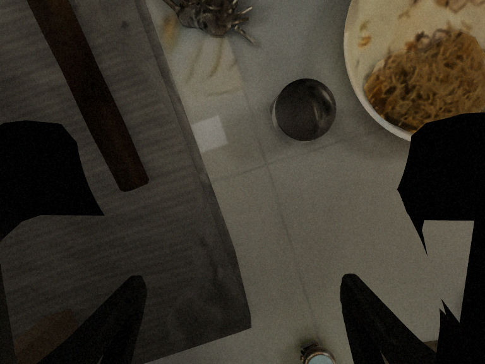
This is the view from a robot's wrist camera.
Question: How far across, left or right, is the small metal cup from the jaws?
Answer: Right 8.5 centimetres.

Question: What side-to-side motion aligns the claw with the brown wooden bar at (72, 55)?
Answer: Left 18.4 centimetres.

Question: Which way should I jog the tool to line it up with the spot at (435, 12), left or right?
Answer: Right.

